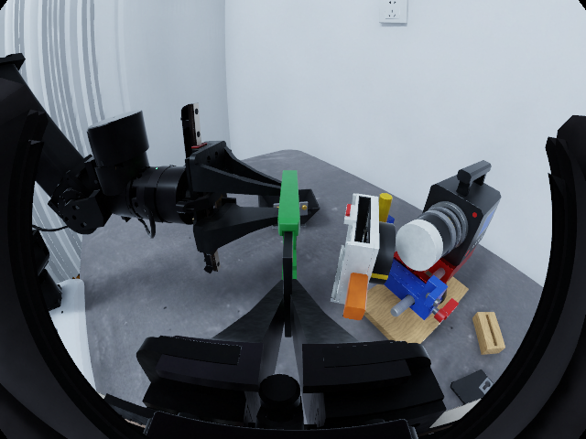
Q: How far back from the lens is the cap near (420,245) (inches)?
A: 9.1 in
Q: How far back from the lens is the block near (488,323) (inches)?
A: 11.6 in
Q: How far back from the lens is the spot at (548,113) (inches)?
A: 10.7 in
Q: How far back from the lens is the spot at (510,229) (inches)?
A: 16.8 in
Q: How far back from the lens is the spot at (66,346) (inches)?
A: 9.4 in
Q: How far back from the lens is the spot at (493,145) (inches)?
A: 16.0 in
